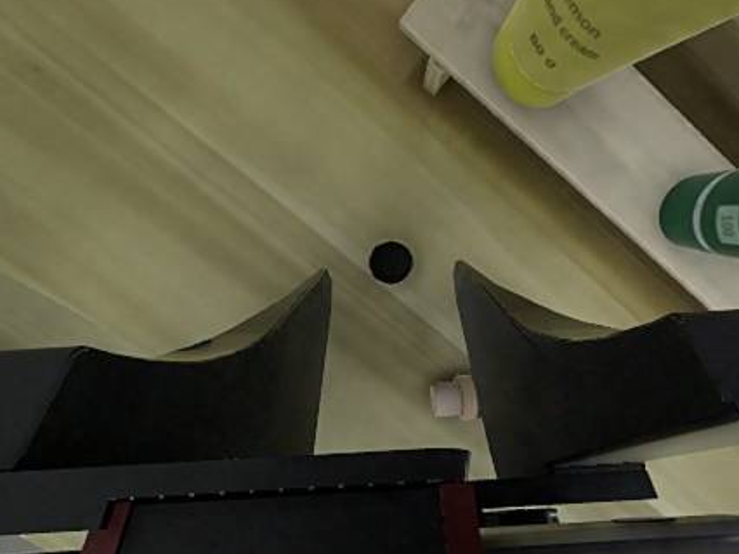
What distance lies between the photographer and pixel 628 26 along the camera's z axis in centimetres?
7.4

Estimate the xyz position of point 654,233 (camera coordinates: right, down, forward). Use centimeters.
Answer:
(12.8, -2.0, 14.3)

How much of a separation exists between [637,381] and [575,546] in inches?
0.80

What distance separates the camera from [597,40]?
0.270 feet

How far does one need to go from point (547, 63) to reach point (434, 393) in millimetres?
158

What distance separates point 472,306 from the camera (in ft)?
0.389

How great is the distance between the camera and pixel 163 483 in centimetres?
3.1

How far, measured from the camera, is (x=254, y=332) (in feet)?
0.294

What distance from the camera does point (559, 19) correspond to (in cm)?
8.6

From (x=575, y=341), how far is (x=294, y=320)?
0.075 m

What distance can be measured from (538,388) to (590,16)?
0.289ft

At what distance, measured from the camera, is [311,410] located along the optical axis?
122mm

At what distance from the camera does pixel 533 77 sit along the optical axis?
112mm

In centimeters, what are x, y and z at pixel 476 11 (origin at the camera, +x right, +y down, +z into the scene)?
(4.4, -10.5, 13.2)

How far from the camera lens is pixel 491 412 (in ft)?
0.354

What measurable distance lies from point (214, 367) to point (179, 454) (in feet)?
0.045

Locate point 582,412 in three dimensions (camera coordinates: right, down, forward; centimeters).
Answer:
(3.4, 2.1, 5.3)
